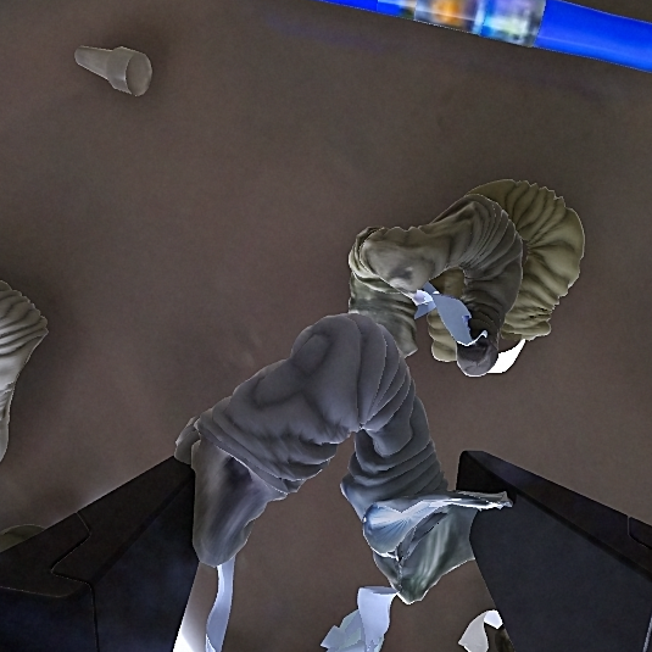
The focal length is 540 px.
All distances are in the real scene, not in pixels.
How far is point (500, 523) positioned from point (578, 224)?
0.112m

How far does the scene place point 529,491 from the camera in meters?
0.084

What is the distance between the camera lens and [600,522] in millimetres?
73

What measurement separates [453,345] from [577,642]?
10.8 cm

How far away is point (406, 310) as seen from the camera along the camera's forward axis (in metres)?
0.167

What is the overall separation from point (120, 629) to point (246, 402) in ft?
0.101

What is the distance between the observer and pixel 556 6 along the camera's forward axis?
16.8 cm

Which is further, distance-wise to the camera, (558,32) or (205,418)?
(558,32)

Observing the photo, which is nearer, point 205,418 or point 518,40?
point 205,418

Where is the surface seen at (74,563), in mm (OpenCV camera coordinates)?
(-27, 25, 56)

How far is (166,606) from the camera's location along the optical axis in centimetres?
7.6

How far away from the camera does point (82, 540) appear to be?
62mm

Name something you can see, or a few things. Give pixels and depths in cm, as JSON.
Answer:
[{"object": "blue pen", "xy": [645, 50], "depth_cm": 17.0}]

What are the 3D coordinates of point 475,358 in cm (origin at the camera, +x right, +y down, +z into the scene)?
(4.0, 0.9, 14.8)

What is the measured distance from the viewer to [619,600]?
0.063 metres

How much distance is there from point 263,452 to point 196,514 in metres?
0.025

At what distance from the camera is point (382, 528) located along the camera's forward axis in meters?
0.085
